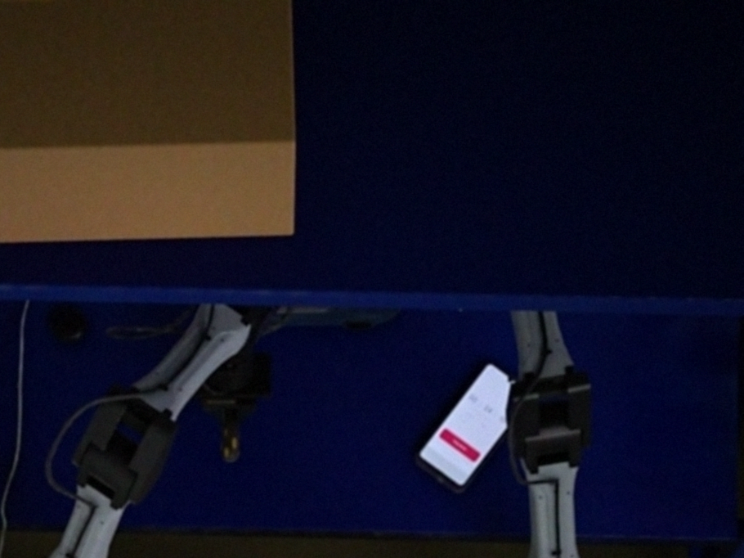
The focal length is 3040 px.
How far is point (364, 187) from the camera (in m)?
2.901
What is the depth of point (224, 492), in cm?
392.3
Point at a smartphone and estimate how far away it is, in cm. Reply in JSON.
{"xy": [447, 456], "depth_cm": 391.4}
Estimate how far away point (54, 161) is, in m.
2.672
